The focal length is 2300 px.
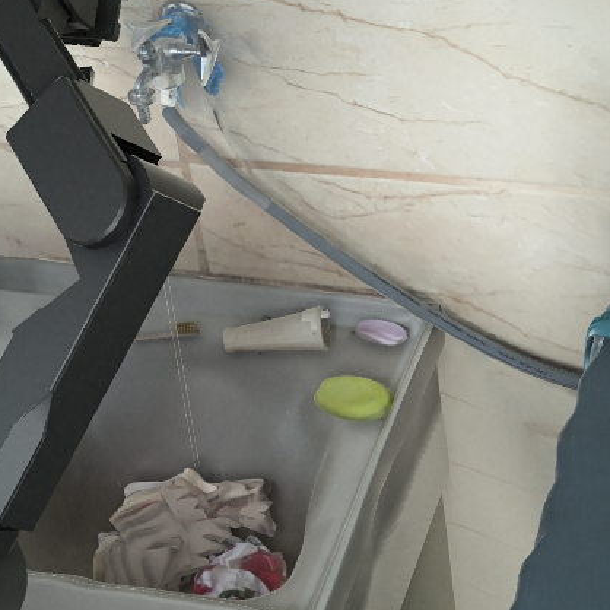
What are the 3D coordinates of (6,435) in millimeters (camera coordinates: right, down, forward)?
(-258, 113, 2002)

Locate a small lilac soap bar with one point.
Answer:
(368, 327)

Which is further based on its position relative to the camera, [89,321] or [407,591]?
[407,591]

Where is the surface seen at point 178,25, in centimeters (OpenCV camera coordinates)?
(-13.9, -30.7, 252.0)

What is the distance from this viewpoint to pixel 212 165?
8.517 feet

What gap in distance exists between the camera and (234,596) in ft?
8.573

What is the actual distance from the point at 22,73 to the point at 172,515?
2.411 ft

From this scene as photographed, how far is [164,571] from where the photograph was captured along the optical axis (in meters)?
2.647

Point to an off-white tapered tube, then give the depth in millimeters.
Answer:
(310, 330), 2687 millimeters

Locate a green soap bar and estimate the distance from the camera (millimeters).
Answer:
(378, 397), 2606 millimeters

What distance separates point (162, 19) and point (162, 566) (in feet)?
2.077

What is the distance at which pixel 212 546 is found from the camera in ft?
8.720

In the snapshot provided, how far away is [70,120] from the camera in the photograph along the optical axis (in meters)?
2.021

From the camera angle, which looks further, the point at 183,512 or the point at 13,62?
the point at 183,512

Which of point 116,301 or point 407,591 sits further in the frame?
point 407,591

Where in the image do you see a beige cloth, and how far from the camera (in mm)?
(172, 547), 2652 mm

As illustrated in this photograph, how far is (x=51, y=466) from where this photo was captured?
6.646 feet

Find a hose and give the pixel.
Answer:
(409,304)

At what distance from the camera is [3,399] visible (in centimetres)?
201.4

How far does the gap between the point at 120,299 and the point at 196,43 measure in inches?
24.00

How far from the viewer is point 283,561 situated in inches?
105.49

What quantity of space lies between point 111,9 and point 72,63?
0.178m
